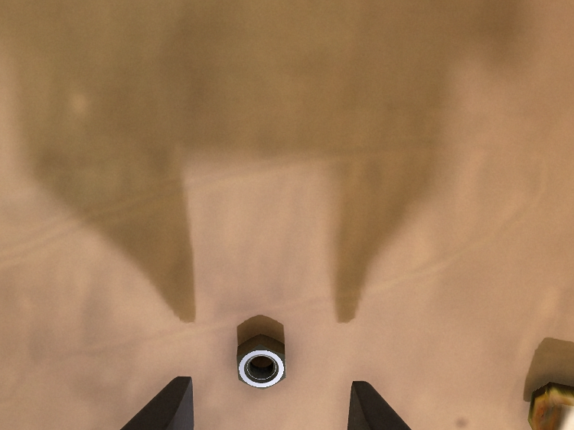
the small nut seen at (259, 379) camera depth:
12.8 centimetres
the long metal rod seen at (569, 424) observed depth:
12.5 centimetres
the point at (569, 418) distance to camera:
12.5 centimetres
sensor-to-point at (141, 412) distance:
9.5 centimetres
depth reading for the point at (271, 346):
12.6 centimetres
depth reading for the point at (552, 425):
12.5 centimetres
